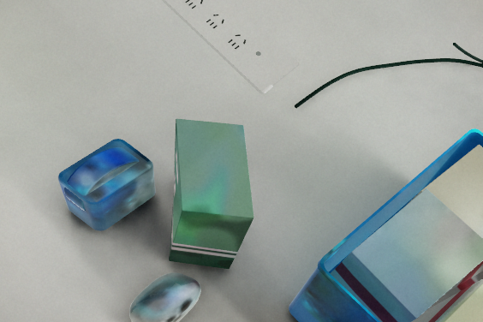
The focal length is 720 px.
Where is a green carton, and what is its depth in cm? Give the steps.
Location: (225, 217)
Edge pixels: (212, 248), (215, 122)
Span in pixels = √((215 − 212)² + (248 − 122)²) = 126 px
Physical span ≈ 12.8 cm
Distance from the camera = focal length × physical span / span in pixels = 720 × 12.8 / 126 = 73.1 cm
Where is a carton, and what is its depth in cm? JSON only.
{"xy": [217, 260], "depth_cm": 78.0}
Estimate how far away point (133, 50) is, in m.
0.922
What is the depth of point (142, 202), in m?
0.822
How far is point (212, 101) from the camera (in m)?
0.903
